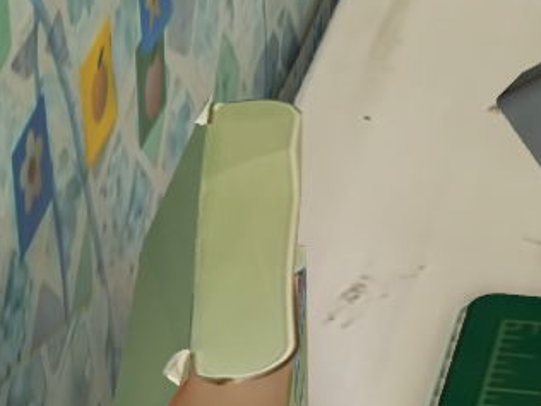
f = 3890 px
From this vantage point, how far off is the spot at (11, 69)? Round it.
Around 65 centimetres

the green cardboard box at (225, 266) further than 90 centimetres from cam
No

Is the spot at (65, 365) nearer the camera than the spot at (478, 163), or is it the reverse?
The spot at (65, 365)

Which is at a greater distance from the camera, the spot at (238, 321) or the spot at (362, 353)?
The spot at (362, 353)

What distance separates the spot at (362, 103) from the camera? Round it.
Around 85 centimetres

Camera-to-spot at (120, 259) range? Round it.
Around 74 centimetres

